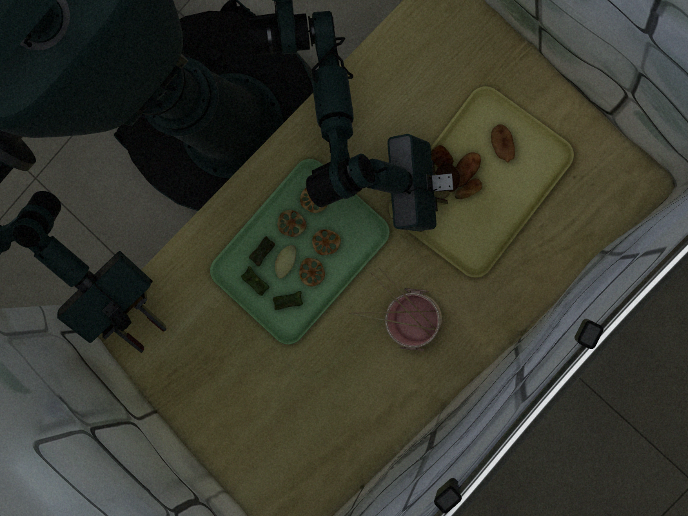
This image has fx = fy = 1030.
**How far does the spot at (576,254) lie from the point of view of this shot, in meters?**
1.86

**Range to the spot at (232,287), in meters?**
1.96

**what is distance of the orange-brown oval food seen at (497,137) to the camera
(Unit: meters)**
1.86

